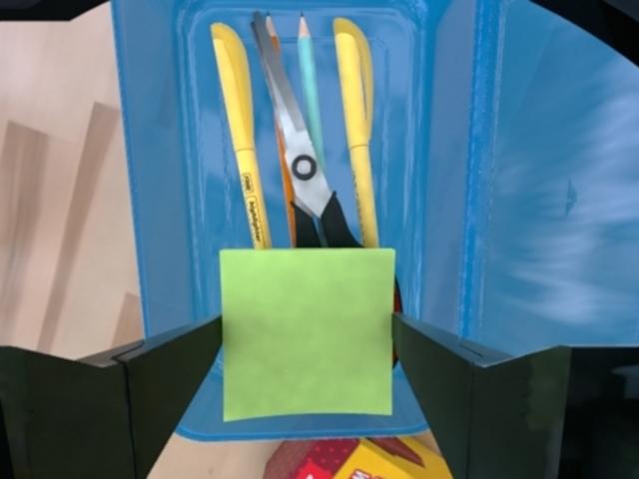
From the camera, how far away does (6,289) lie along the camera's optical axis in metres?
0.141

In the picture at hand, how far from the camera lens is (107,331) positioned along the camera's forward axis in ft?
0.472

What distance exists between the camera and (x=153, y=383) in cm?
6.7

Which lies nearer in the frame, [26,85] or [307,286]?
[307,286]

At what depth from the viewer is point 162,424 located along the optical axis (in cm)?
6.9

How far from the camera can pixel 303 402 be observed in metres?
0.106

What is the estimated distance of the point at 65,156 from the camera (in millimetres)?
132

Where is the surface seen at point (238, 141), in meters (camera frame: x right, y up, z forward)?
(-0.041, 0.049, 0.116)

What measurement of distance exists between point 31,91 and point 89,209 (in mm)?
69

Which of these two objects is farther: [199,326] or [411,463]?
[411,463]

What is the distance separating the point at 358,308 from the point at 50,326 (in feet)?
0.623

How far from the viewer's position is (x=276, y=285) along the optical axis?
0.101m

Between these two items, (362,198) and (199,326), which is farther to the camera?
(362,198)

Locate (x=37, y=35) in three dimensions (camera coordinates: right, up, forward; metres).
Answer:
(-0.152, 0.110, 0.125)

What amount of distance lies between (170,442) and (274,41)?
9.67 inches

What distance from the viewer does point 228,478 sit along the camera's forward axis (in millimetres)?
155
